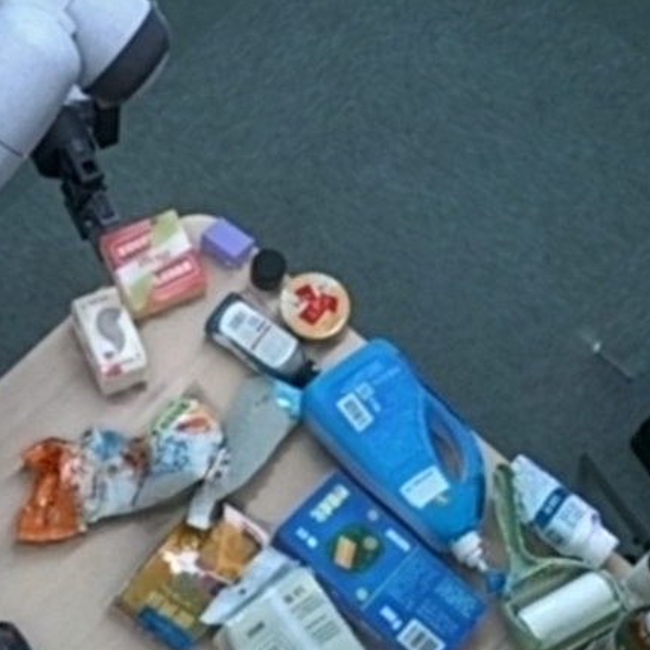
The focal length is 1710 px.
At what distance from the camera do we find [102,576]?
1769mm

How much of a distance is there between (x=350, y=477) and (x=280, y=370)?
0.445ft

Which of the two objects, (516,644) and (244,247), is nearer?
(516,644)

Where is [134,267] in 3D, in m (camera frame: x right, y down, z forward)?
(-0.211, -0.064, 1.892)

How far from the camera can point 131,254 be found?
189.8 centimetres

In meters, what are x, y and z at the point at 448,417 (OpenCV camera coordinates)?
(0.128, 0.097, 1.830)

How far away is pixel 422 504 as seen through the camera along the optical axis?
1.780 metres

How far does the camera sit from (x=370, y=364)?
1834 millimetres

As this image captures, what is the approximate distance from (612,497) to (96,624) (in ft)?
2.661

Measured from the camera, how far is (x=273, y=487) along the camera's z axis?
6.026 ft

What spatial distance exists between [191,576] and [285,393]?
231 millimetres

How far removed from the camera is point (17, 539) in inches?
69.77

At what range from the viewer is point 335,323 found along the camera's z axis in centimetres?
189.5

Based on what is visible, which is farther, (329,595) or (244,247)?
(244,247)

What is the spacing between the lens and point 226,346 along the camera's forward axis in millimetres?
1899

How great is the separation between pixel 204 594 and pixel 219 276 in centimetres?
37.2
